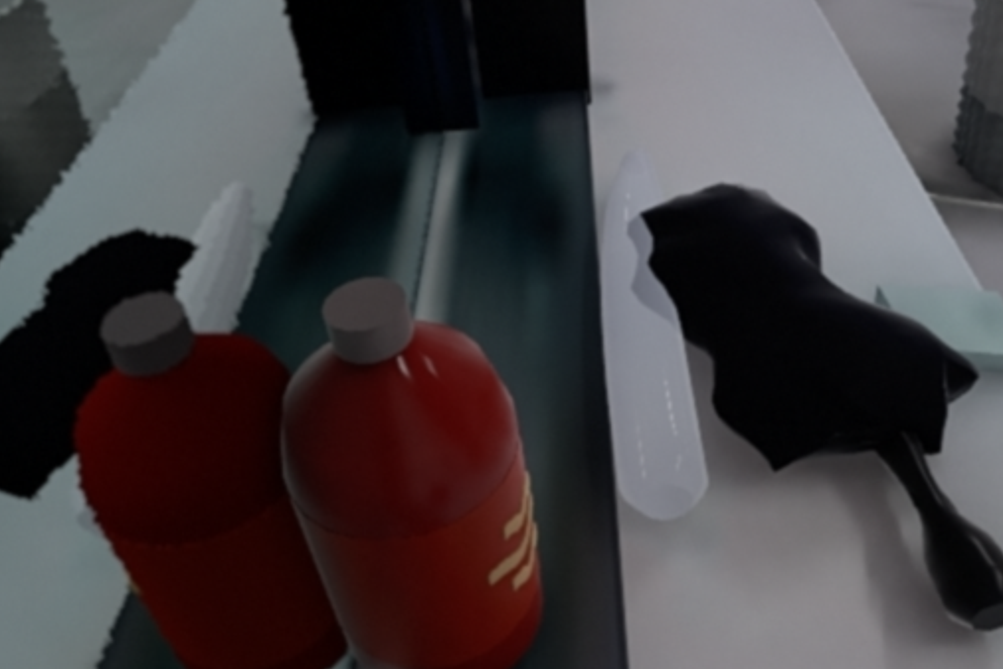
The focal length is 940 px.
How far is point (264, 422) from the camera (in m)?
0.36
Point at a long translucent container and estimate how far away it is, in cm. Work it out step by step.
Location: (655, 353)
Edge pixels: (603, 341), (680, 329)
Span in pixels = √((680 - 603)² + (341 - 329)²) = 78 px
Real span ≈ 4.8 cm
Depth = focal length · real span / span in pixels = 940 · 4.8 / 78 = 57.8 cm
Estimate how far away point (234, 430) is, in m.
0.33
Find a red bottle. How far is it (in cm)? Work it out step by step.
Location: (412, 567)
Edge pixels: (306, 541), (530, 484)
Span in pixels = √((530 - 306)² + (541 - 484)²) = 231 px
Real span ≈ 9.6 cm
Depth = focal length · real span / span in pixels = 940 · 9.6 / 231 = 39.1 cm
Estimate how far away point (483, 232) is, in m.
0.73
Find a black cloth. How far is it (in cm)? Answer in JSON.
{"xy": [873, 381], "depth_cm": 49.4}
